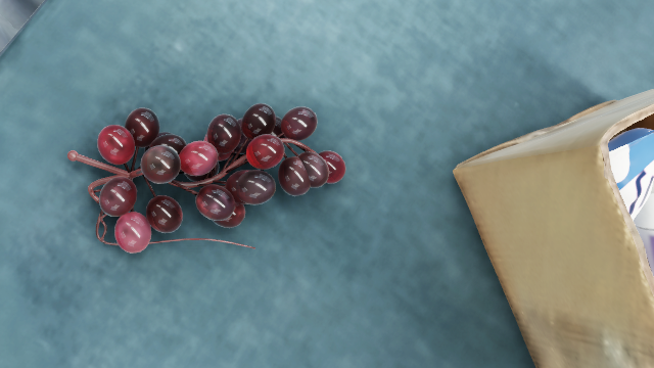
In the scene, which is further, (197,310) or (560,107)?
(560,107)

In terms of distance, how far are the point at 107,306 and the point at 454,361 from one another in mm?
215

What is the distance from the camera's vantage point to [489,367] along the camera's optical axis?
43.5cm

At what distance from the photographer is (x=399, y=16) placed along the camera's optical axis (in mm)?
437

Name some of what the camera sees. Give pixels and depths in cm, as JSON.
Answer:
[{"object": "red grapes", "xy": [269, 132], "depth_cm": 38.1}]

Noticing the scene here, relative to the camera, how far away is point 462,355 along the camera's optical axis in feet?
1.415

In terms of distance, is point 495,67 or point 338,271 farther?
point 495,67

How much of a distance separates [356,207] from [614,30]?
8.83 inches

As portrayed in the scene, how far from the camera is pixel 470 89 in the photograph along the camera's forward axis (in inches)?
17.51

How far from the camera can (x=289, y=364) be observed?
407mm

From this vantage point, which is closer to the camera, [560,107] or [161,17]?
[161,17]

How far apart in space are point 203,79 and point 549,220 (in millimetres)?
214

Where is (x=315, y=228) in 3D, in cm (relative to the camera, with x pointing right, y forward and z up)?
(-0.7, 41.6, -2.7)

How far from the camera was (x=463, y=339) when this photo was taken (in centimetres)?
43.2

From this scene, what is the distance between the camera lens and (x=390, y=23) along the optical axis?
17.15 inches

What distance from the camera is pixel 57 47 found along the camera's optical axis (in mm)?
390

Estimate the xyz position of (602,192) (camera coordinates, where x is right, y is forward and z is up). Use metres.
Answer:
(0.121, 0.298, -0.004)

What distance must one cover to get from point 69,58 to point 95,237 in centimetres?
10.4
